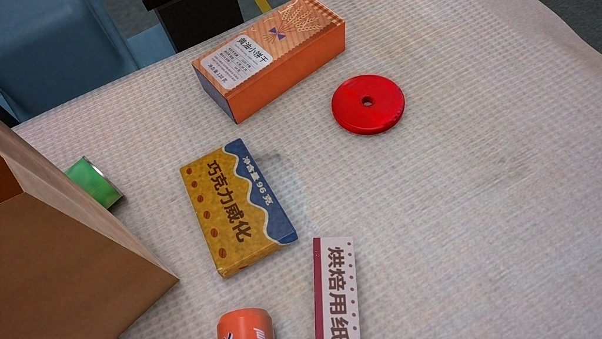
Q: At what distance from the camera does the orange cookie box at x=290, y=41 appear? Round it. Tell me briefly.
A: 58 cm from the camera.
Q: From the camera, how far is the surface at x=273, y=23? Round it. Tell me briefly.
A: 60 cm or so.
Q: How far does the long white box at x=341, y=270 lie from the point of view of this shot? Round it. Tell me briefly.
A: It's roughly 42 cm from the lens.
